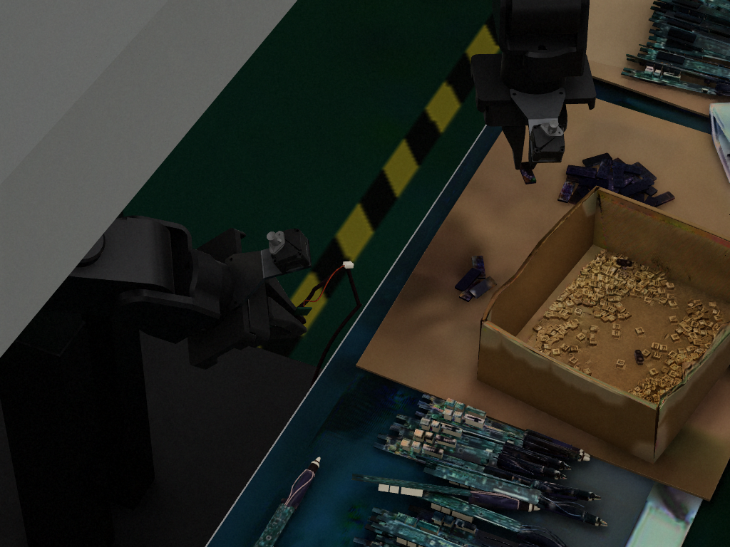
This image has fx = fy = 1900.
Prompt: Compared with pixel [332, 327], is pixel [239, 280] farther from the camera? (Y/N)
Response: N

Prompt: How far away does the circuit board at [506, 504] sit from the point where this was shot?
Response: 1.5m

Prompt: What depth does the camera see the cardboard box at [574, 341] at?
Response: 1.6m

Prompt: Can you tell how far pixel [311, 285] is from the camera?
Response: 2.7m

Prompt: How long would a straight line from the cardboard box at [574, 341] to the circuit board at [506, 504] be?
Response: 0.2m

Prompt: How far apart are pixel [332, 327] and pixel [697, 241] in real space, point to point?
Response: 1.1m

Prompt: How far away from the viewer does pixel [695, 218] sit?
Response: 1.8m

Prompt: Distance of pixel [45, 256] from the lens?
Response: 0.7m

